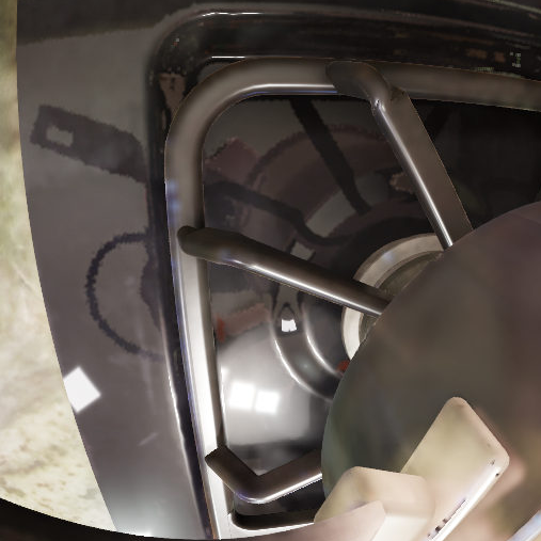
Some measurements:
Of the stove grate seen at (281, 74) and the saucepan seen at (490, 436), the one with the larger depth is the stove grate.
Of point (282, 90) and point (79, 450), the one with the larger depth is point (79, 450).
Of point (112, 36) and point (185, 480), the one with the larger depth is point (185, 480).
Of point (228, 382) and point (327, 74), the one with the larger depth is point (228, 382).
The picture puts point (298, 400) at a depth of 0.238 m.
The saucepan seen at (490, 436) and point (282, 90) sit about 0.126 m from each other.
